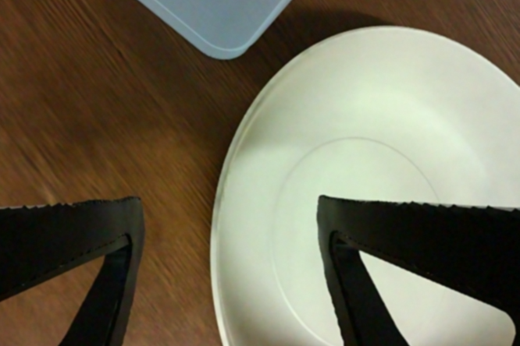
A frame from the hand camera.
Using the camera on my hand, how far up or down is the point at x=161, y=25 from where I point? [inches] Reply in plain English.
Looks like 2.6 inches up.
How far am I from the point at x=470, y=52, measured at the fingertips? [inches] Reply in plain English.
Something like 6.2 inches.
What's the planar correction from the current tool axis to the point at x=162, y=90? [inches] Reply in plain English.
1.3 inches left and 1.3 inches up, roughly.
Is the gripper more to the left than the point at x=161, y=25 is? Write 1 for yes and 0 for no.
0
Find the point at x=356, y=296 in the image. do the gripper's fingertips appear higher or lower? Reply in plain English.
The gripper's fingertips are higher in the image.
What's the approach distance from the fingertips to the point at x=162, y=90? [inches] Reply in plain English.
3.2 inches.
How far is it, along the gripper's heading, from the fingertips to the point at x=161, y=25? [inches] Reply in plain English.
Roughly 3.9 inches.
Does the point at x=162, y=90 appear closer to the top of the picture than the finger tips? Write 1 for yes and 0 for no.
1.
